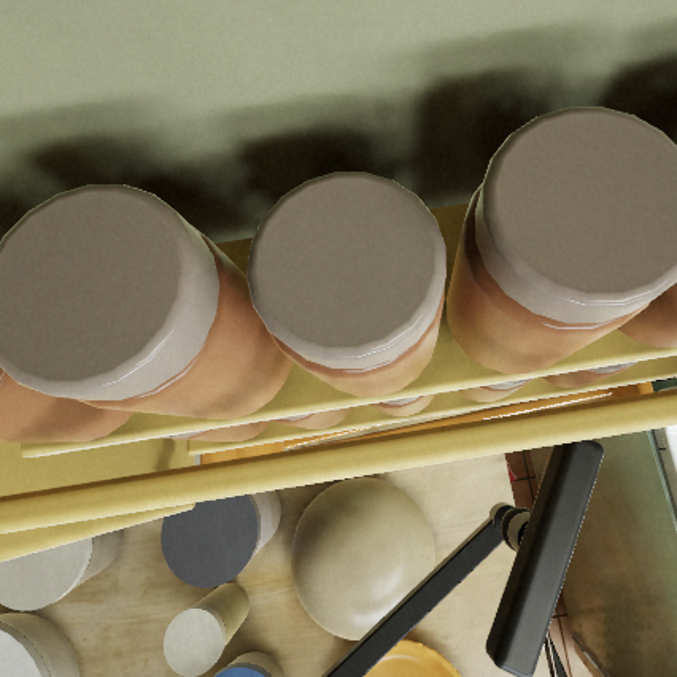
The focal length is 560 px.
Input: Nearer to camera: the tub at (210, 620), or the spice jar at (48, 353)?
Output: The spice jar
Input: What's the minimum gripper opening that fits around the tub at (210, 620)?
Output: 6.0 cm
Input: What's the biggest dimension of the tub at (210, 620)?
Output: 13.0 cm
